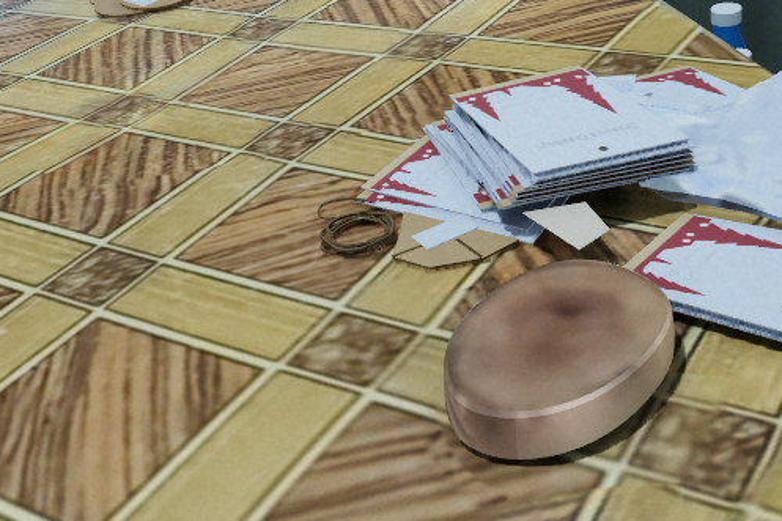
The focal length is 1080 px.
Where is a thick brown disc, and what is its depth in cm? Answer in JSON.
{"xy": [570, 369], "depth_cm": 32.7}
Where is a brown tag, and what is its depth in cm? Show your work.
Pixel: (425, 249)
Edge pixels: (398, 239), (512, 245)
Span in the image = √((512 − 398)² + (245 − 239)²) = 114 px
Real span ≈ 4.8 cm
Depth = focal length × real span ÷ span in the image = 1080 × 4.8 ÷ 114 = 45.5 cm
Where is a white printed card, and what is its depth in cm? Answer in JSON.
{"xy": [416, 173], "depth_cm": 48.4}
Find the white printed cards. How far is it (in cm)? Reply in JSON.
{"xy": [774, 262], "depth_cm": 38.0}
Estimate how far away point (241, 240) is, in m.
0.459
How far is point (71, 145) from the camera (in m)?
0.572
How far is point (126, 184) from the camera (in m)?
0.521
